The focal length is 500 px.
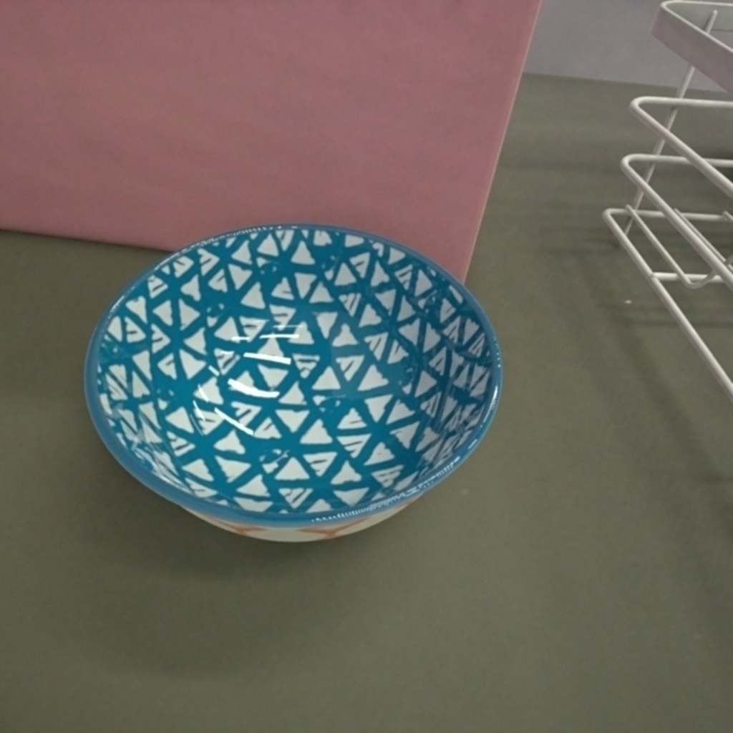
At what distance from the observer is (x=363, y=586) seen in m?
0.156

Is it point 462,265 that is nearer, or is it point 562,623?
point 562,623

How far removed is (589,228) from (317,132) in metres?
0.191

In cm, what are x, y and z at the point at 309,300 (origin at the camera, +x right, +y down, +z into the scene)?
(-2.2, -2.6, 19.7)

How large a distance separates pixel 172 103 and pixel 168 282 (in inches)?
3.54

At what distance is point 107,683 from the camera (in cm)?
13.5

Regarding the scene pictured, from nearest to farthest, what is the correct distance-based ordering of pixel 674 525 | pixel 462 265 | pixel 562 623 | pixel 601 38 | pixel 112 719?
pixel 112 719, pixel 562 623, pixel 674 525, pixel 462 265, pixel 601 38

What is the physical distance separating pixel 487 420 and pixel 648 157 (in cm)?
21.5

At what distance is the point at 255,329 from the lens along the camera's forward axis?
0.194 m

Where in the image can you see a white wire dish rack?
(669, 28)

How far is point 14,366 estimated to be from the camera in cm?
20.5

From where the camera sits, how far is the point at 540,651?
0.148 meters

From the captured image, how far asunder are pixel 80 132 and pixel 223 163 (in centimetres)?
6.3

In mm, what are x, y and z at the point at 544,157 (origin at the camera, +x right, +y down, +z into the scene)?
(133, -156, 374)

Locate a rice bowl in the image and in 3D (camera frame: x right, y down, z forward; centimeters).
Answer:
[187, 382], at (-6.2, 0.6, 17.4)

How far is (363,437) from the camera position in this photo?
179 millimetres

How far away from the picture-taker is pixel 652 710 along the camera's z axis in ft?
0.459

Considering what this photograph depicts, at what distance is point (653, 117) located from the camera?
447 millimetres

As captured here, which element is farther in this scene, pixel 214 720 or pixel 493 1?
pixel 493 1
